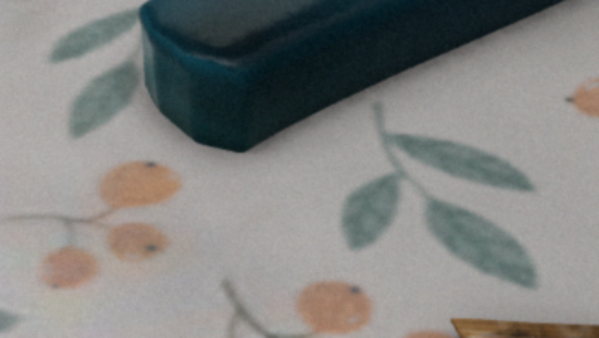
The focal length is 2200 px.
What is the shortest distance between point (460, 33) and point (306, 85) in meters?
0.061

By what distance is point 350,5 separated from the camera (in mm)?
657

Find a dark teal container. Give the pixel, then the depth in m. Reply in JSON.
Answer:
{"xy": [312, 6], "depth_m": 0.654}

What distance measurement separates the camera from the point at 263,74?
2.103 feet

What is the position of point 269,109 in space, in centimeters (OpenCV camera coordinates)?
(-0.9, -1.7, 65.1)

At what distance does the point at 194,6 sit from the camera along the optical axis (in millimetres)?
653

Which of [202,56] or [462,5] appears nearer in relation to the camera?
[202,56]

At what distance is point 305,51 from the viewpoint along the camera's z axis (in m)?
0.649

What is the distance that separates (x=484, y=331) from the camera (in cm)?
59.0

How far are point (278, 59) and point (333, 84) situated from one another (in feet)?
0.090

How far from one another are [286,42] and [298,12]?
0.012 meters

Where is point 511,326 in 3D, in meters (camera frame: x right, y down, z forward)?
(0.057, 0.042, 0.591)

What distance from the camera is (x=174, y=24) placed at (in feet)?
2.121

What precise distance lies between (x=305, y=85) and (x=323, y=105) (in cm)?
1.5

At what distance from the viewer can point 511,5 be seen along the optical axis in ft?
2.279

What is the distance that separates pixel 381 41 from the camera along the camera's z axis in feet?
2.187
